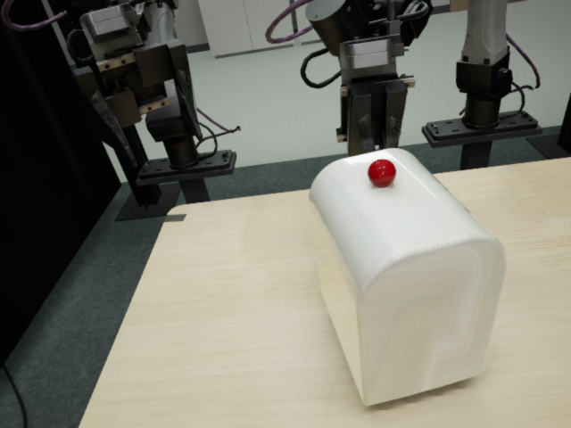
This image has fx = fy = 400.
- Can you estimate how far the white storage box near (x=428, y=265) is from the spot at (x=223, y=411), in mm?
- 283 millimeters
- I'd like the distance from the camera to the spot at (x=12, y=395). In mm, please.
- 1280 millimeters
- Which is nearest the camera out of the white storage box near (x=428, y=265) and the spot at (x=163, y=276)?
- the white storage box near (x=428, y=265)
